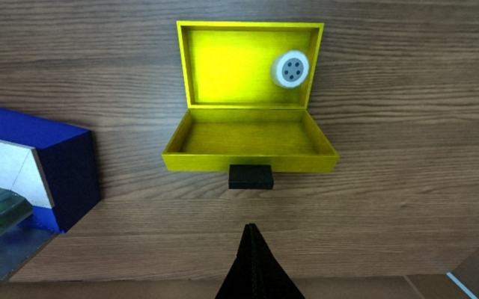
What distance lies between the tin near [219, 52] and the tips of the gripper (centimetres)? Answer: Approx. 16.5cm
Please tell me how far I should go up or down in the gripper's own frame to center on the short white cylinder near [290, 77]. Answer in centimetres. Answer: Up by 10.5cm
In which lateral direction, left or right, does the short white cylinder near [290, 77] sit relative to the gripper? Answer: Right
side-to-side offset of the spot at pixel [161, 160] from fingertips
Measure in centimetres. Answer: Left by 11.8cm
